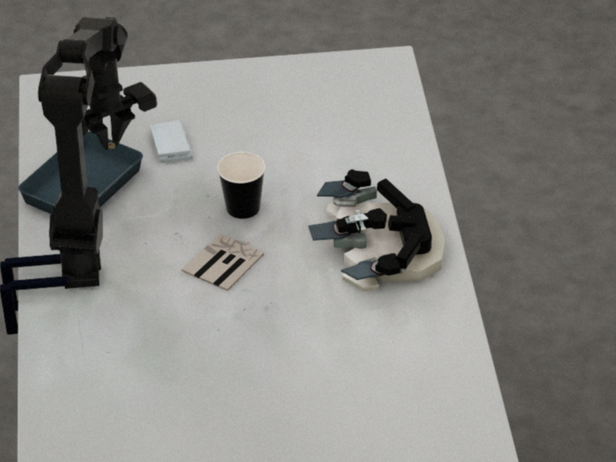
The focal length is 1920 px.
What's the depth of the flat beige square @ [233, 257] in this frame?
3.45 metres
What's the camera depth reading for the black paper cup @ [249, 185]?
3.48 metres
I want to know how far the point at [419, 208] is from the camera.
3.47 metres
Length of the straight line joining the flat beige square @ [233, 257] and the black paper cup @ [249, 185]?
0.13 metres
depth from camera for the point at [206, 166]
3.65 metres
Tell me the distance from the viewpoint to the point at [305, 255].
3.46 metres
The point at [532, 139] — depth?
4.87 metres
